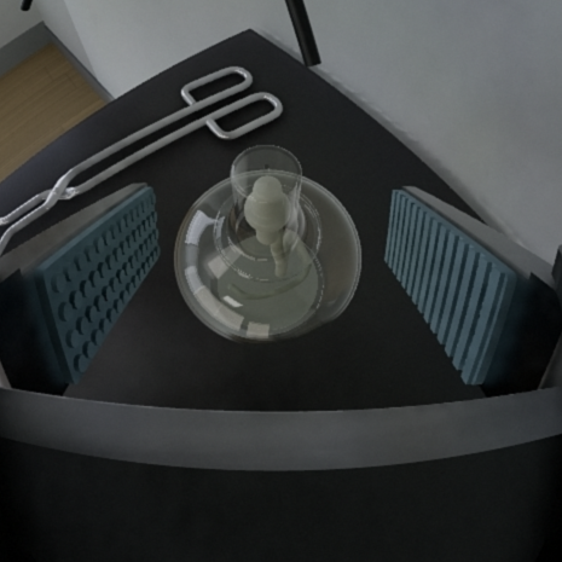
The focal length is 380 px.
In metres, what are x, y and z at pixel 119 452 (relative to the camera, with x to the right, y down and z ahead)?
(-0.011, 0.012, 0.022)

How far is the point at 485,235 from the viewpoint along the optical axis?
0.215 feet

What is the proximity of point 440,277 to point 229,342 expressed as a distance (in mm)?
161

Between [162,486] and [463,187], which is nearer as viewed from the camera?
[162,486]

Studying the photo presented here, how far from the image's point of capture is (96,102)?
121.6cm

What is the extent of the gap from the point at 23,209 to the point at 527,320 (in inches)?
11.24

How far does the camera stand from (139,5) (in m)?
0.47

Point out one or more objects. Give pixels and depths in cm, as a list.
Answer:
- black metal tripod stand (310, 56): 10.8 cm

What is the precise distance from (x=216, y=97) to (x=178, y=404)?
0.728 ft

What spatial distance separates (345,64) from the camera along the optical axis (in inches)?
10.86

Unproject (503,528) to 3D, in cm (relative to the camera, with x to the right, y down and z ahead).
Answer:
(1.2, 1.4, 1.6)

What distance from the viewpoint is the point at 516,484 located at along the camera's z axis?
18 mm

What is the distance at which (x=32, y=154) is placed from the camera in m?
1.14

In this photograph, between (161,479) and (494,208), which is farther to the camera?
(494,208)

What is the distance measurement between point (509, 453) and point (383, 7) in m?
0.27

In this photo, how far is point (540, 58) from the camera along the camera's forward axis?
0.15m

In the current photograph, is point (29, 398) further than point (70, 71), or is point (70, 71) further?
point (70, 71)

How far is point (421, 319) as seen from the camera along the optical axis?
22.7 centimetres
